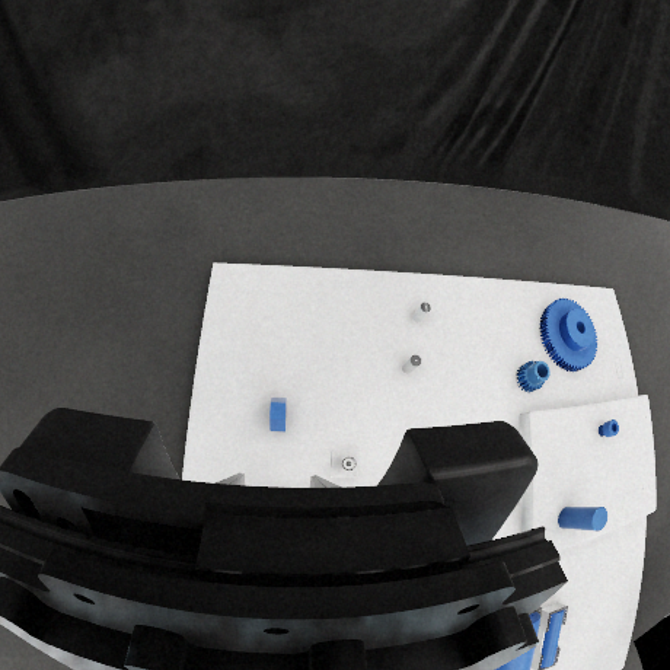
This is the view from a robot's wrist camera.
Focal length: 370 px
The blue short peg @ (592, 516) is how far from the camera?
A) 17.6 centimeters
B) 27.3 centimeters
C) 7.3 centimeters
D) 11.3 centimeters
A)
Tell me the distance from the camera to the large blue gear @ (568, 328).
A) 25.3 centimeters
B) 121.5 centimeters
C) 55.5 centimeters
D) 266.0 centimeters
A)
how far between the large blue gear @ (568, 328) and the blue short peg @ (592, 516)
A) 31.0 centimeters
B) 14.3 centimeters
B)
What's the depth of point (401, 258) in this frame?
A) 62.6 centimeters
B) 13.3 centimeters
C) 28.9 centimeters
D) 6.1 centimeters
C)
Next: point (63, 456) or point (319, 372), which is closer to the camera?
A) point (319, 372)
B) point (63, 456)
B)
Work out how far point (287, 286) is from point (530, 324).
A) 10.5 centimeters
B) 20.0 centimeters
B)
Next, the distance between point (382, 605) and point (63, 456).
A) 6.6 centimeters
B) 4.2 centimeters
B)
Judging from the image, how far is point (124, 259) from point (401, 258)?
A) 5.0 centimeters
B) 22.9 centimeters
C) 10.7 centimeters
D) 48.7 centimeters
B)
